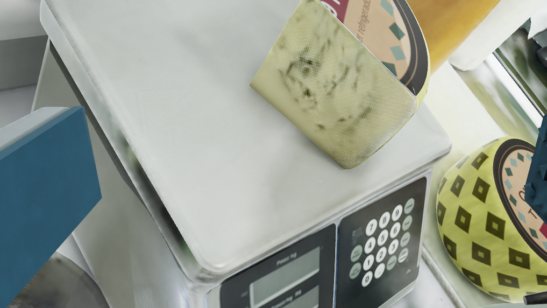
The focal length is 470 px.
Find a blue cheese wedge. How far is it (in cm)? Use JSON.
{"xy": [349, 80], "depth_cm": 31.3}
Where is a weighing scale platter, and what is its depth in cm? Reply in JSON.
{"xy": [208, 135], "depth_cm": 32.1}
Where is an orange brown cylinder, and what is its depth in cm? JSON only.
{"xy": [453, 9], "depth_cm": 57.4}
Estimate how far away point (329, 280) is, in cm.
39.8
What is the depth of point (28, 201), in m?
0.074
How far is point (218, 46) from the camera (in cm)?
36.5
